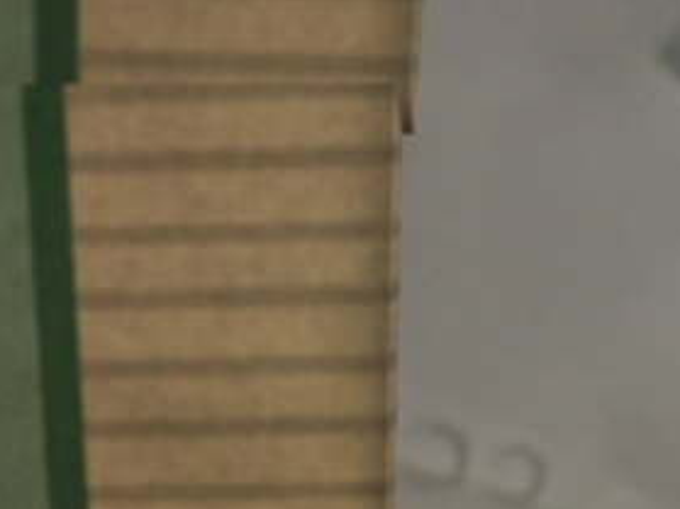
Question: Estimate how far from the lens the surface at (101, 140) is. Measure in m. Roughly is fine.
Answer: Approximately 0.12 m.

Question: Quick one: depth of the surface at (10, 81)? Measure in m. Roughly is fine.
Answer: Approximately 0.11 m.

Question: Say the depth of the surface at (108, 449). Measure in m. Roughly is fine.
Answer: Approximately 0.12 m.

